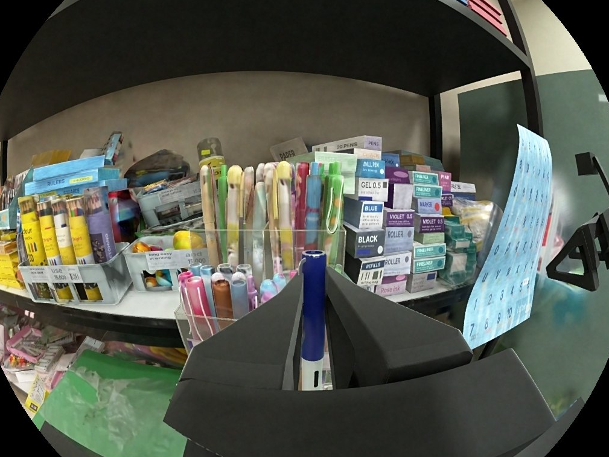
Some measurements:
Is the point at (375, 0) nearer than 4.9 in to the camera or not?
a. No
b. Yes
a
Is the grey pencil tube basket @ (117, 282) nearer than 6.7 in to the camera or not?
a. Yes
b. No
b
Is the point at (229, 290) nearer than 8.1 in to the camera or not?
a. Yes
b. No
a
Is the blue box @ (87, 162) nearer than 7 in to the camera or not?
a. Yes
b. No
b
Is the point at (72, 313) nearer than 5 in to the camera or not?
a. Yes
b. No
b
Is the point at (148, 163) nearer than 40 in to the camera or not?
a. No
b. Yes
b
